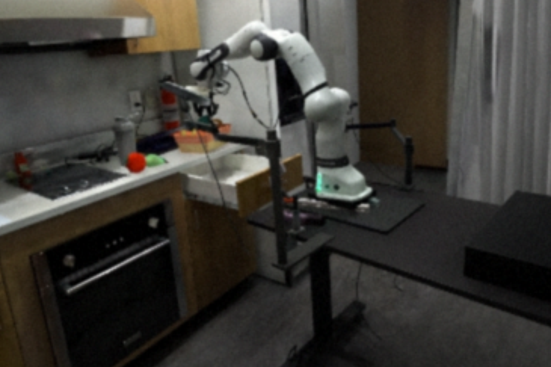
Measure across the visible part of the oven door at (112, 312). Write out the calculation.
True span ≈ 58.0 cm
Edges: (50, 341), (182, 280)
Span in the image = √((182 − 50)² + (341 − 280)²) = 145 px
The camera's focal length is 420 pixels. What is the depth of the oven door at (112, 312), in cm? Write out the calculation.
Depth = focal length × true span / span in the image = 420 × 58.0 / 145 = 168.0 cm
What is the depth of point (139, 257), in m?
1.68
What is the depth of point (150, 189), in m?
1.78
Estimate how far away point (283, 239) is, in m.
1.19
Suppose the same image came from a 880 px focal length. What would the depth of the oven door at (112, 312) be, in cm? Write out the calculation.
Depth = focal length × true span / span in the image = 880 × 58.0 / 145 = 352.0 cm
